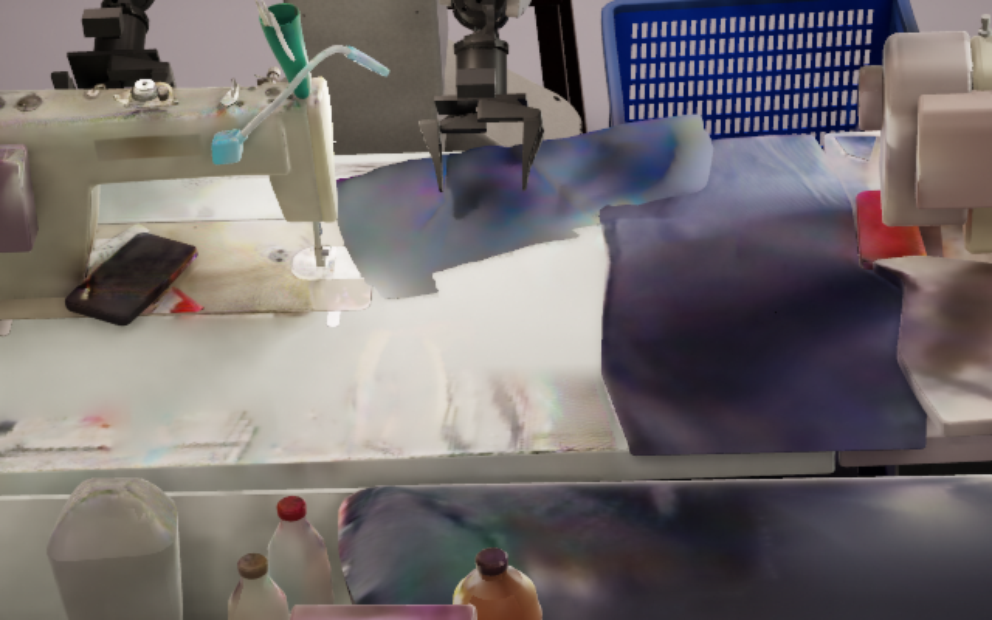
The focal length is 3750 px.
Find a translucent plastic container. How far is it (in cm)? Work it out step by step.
Pixel: (112, 571)
Edges: (46, 548), (179, 548)
Size in the image = 179 - 46 = 133 px
Real size ~ 13.5 cm
Distance from the camera = focal length * real size / size in the image = 3750 * 13.5 / 133 = 380.6 cm
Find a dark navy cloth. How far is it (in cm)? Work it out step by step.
Pixel: (781, 323)
Edges: (603, 298), (900, 291)
Size in the image = sqrt((900 - 603)**2 + (298 - 291)**2) = 297 px
Real size ~ 32.0 cm
Distance from the camera = focal length * real size / size in the image = 3750 * 32.0 / 297 = 404.0 cm
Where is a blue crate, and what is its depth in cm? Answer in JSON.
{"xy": [882, 14], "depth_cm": 479.4}
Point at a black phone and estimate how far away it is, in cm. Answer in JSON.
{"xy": [120, 289], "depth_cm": 410.9}
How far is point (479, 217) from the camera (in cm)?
418.9
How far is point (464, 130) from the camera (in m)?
4.207
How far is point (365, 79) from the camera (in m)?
4.563
